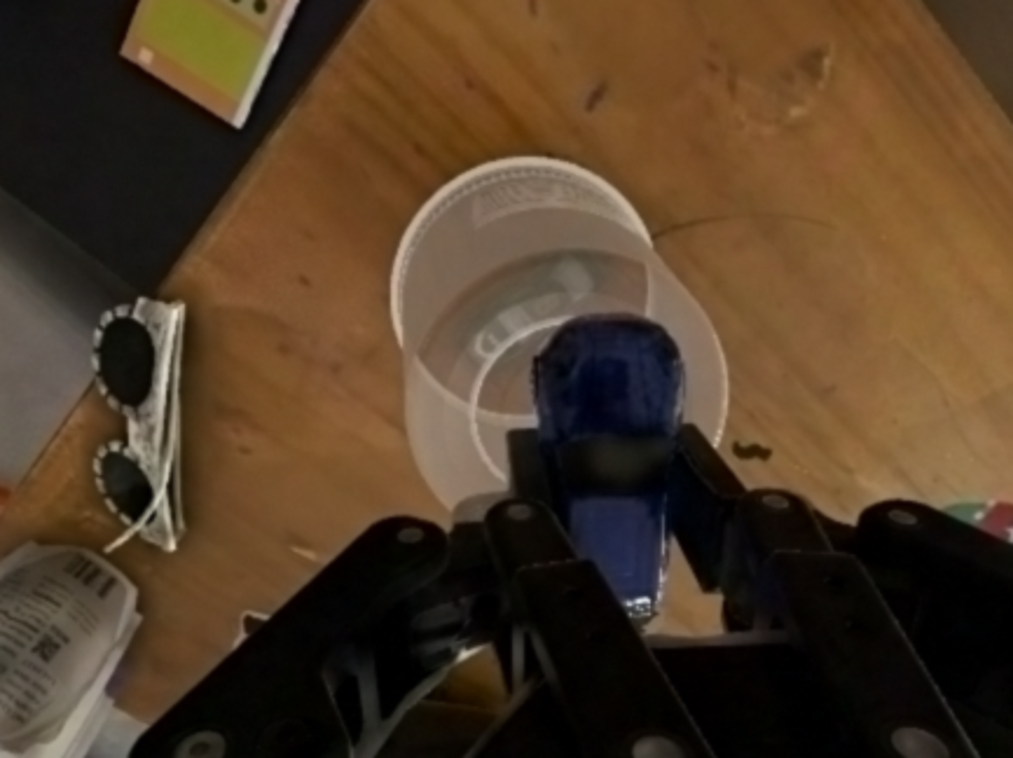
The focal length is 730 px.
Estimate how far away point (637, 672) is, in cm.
7.9
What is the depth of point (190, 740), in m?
0.08
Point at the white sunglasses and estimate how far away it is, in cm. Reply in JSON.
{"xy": [129, 473], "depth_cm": 32.9}
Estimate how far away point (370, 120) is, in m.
0.29
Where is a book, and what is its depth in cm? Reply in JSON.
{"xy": [225, 31], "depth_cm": 72.8}
